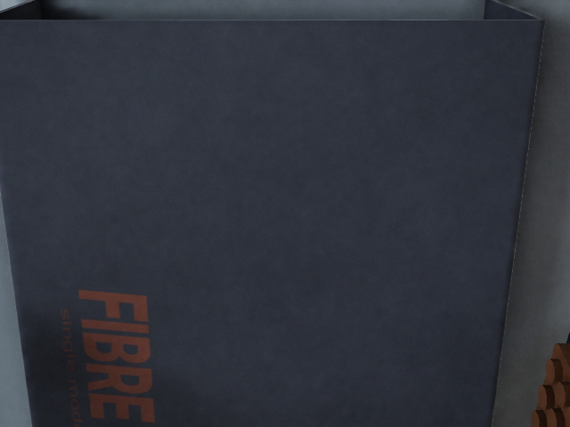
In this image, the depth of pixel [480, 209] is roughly 10 centimeters.
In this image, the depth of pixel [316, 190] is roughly 10 centimeters.
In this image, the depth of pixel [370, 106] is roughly 10 centimeters.
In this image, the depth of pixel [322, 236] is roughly 10 centimeters.
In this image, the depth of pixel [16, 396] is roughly 14 centimeters.
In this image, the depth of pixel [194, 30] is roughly 9 centimeters.
